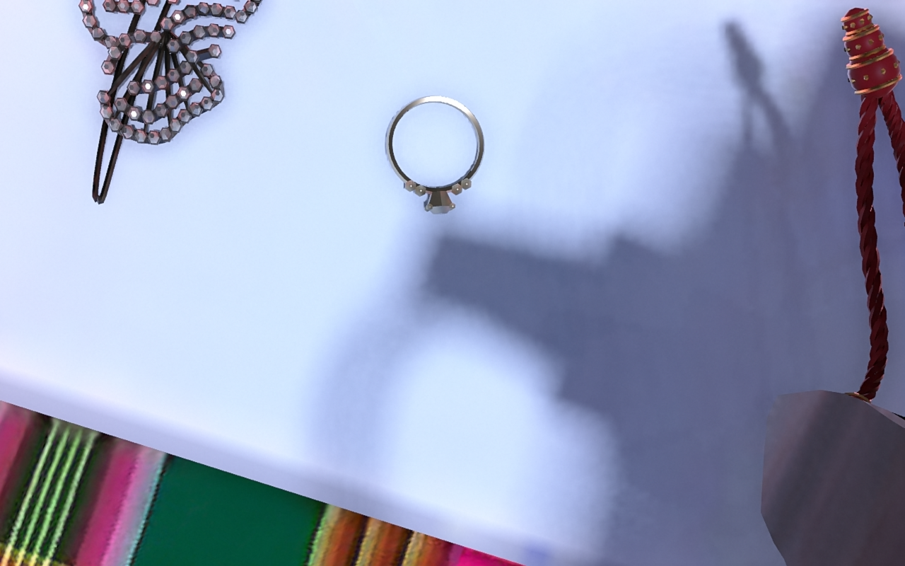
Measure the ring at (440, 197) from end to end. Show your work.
Actual size ≈ 2.1 cm
Opposite edges: (400, 109), (471, 186)
Size in the image = sqrt((471 - 400)^2 + (186 - 109)^2) = 105 px
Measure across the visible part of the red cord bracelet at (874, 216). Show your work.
Actual size ≈ 6.1 cm
Opposite edges: (872, 15), (876, 391)
Size in the image = sqrt((876 - 872)^2 + (391 - 15)^2) = 376 px
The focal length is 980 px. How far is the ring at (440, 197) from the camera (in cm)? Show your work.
Distance = focal length * actual size / size in the image = 980 * 2.1 / 105 = 19.6 cm
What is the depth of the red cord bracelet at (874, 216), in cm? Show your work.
Distance = focal length * actual size / size in the image = 980 * 6.1 / 376 = 15.9 cm
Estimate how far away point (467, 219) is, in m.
0.197
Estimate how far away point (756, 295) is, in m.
0.206
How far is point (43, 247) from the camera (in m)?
0.185
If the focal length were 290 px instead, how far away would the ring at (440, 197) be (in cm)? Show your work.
Distance = focal length * actual size / size in the image = 290 * 2.1 / 105 = 5.8 cm
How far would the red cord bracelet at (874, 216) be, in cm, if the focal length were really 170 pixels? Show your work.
Distance = focal length * actual size / size in the image = 170 * 6.1 / 376 = 2.8 cm
